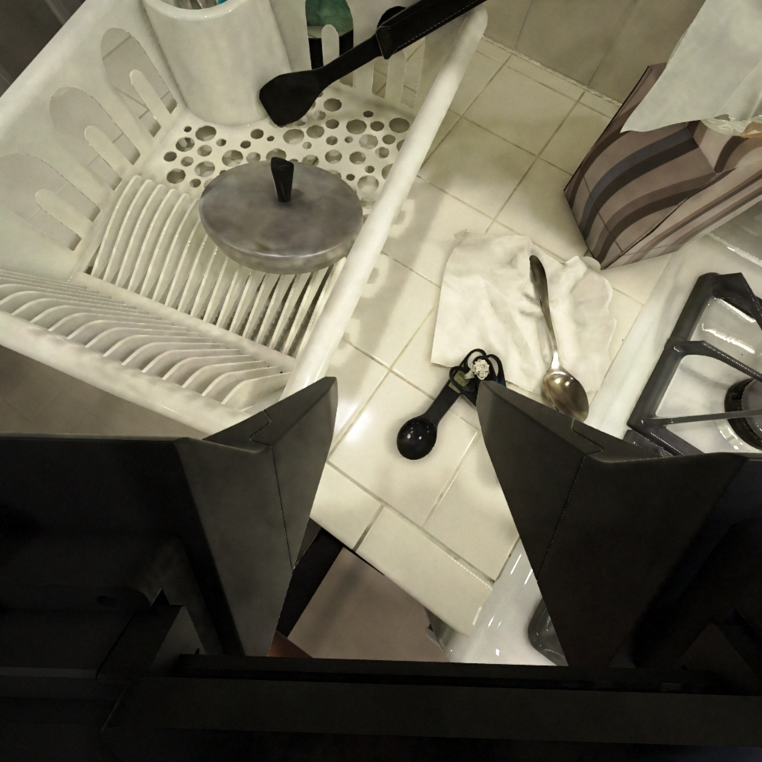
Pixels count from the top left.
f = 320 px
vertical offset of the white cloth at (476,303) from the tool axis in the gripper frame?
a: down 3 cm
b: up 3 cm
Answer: a
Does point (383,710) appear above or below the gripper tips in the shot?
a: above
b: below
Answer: b
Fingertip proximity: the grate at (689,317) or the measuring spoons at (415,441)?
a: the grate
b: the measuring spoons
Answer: b
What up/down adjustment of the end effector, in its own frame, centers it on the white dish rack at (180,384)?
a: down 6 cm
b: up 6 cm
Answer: a
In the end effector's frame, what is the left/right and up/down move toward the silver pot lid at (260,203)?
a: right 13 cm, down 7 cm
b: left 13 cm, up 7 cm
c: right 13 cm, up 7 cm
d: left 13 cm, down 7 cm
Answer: b
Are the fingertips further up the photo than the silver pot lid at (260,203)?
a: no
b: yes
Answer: a
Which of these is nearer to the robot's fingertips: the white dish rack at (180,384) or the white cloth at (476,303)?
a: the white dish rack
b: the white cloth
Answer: a
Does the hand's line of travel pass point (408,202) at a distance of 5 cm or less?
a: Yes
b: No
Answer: b
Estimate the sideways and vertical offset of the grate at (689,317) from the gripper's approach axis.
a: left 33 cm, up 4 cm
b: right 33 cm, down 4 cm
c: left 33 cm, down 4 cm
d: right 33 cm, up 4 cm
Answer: b
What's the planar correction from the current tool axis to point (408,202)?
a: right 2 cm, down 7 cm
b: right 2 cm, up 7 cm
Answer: b
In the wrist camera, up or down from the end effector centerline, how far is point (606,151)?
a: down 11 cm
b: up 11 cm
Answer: b
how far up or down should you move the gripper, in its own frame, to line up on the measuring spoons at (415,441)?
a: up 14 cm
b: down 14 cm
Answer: b
